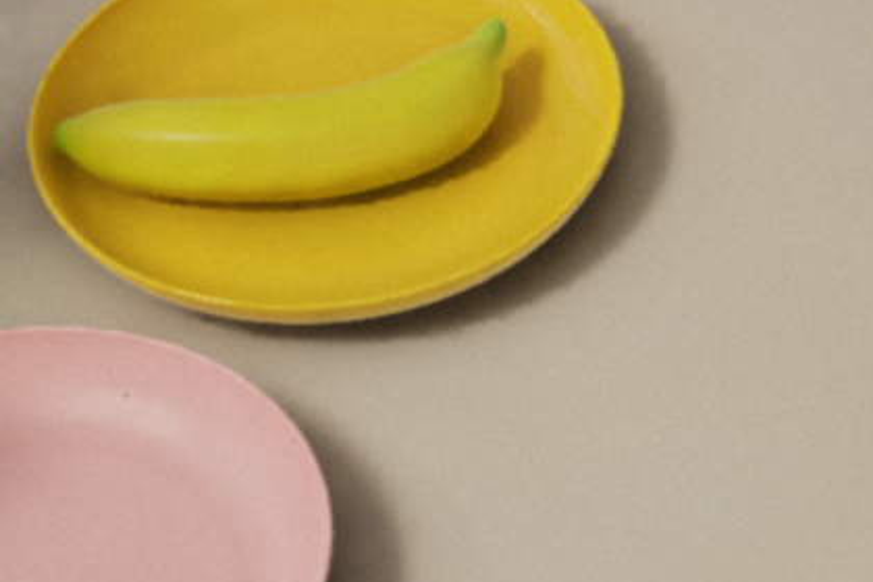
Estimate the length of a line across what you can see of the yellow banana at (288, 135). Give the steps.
Actual size ≈ 13.5 cm
Endpoints: (101, 178), (500, 88)
Apparent size = √((500 - 101)² + (178 - 88)²) = 409 px
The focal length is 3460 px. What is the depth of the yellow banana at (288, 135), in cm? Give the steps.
Depth = focal length · actual size / apparent size = 3460 · 13.5 / 409 = 114.2 cm
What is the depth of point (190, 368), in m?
1.063
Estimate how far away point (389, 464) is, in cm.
106.3
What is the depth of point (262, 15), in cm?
122.1
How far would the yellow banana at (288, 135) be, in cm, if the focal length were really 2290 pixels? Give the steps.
Depth = focal length · actual size / apparent size = 2290 · 13.5 / 409 = 75.6 cm
